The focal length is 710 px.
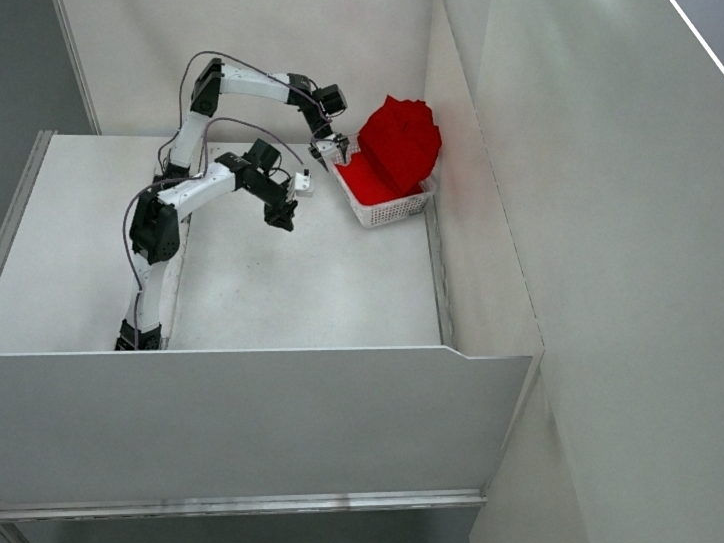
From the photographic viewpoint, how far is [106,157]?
7.346 ft

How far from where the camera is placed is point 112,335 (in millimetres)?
1793

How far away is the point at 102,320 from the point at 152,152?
2.206ft

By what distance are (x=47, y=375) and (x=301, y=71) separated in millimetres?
1326

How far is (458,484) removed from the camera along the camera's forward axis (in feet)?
5.152

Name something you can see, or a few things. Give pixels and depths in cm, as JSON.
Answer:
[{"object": "white plastic basket", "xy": [367, 214], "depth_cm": 201.8}]

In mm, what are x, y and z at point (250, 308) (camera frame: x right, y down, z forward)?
(-295, 98, 1871)

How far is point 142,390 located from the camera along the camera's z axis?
1.220m

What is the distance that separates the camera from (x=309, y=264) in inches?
78.05

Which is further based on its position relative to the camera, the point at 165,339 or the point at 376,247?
the point at 376,247

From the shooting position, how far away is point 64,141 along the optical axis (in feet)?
7.484

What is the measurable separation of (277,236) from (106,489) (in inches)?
33.38

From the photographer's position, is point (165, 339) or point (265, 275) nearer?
point (165, 339)

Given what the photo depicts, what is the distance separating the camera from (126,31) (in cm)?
206.8

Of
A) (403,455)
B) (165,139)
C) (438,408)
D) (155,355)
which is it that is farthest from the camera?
(165,139)

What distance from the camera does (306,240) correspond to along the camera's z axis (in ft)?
6.703

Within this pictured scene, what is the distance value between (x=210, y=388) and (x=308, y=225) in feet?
3.043

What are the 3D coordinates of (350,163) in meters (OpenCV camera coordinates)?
(-0.036, -0.337, 2.207)
